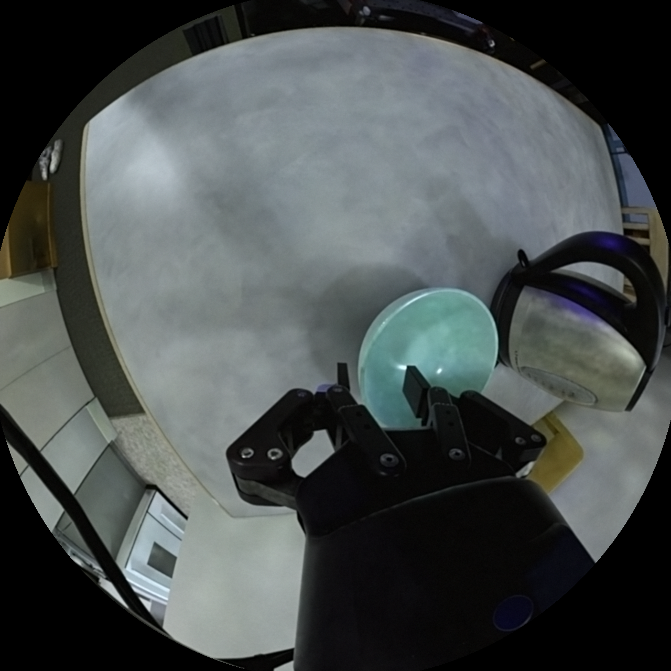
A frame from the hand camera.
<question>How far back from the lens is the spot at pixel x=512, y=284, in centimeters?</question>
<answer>23.8 centimeters</answer>
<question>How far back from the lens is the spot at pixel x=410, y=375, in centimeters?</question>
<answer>15.6 centimeters</answer>
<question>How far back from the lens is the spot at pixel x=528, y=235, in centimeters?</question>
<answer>24.5 centimeters</answer>
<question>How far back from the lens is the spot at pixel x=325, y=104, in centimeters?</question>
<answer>17.0 centimeters</answer>
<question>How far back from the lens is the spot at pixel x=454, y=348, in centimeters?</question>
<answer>25.7 centimeters</answer>
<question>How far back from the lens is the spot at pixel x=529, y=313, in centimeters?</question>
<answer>20.2 centimeters</answer>
